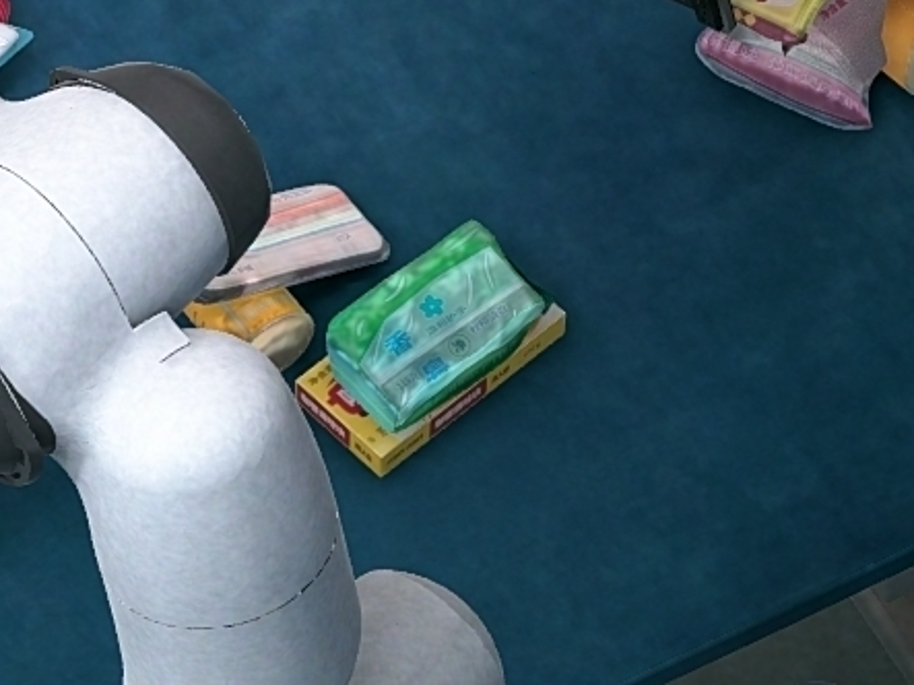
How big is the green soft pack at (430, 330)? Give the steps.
Physical size ≈ 12.4 cm
Edges: (348, 392), (515, 267)
Apparent size = √((515 - 348)² + (392 - 267)²) = 209 px
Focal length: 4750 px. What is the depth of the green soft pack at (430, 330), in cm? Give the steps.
Distance = focal length · physical size / apparent size = 4750 · 12.4 / 209 = 281.8 cm
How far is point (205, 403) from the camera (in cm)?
204.5
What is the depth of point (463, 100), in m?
2.944
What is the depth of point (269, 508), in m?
2.062
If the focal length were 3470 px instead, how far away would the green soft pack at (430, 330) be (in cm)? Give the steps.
Distance = focal length · physical size / apparent size = 3470 · 12.4 / 209 = 205.9 cm
